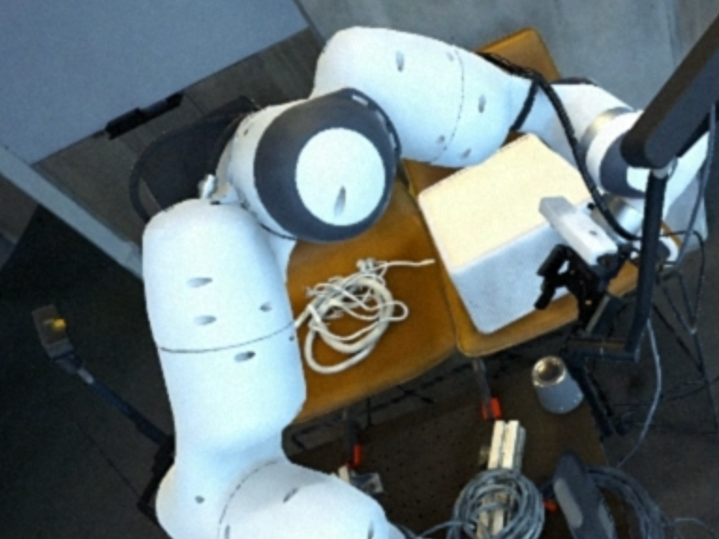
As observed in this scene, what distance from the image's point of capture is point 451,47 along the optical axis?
55.3 cm

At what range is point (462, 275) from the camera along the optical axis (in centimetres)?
98.7

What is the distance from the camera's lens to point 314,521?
49.5 centimetres

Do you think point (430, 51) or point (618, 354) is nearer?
point (430, 51)

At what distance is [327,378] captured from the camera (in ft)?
4.174

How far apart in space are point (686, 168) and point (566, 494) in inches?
18.23

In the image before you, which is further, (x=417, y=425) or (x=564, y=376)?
(x=417, y=425)

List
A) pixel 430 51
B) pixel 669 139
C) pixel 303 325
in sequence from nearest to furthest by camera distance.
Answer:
pixel 669 139 → pixel 430 51 → pixel 303 325

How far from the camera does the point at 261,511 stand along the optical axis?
52.3 centimetres

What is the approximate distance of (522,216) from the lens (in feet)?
3.268

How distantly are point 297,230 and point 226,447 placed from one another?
0.643 feet

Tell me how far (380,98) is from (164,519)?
17.48 inches

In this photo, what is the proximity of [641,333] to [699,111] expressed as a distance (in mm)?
267

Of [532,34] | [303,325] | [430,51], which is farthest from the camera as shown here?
[303,325]

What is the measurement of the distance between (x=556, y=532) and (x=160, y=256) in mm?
644

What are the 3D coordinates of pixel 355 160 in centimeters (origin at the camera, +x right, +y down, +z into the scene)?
(0.0, -7.8, 45.0)

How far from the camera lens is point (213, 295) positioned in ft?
1.590

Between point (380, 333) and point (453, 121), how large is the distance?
0.762 m

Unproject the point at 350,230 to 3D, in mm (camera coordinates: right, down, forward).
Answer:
(-4, -30, 467)

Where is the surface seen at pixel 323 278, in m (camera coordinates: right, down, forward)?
(-0.076, 0.024, 1.481)

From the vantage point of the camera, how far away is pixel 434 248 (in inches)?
52.02

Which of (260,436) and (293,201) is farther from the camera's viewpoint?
(260,436)

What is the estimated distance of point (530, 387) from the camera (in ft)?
3.154
